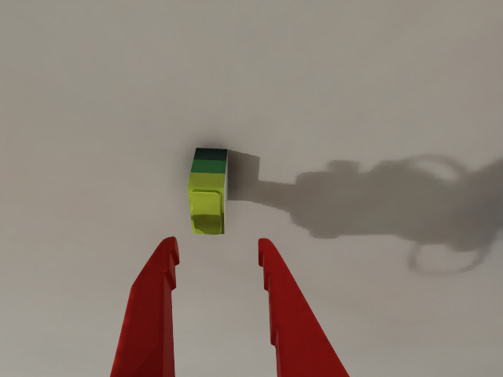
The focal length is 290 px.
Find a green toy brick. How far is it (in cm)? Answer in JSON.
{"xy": [206, 184], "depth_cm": 12.5}
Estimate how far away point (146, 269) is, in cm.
10.7
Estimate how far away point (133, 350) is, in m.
0.084
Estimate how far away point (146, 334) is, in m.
0.088
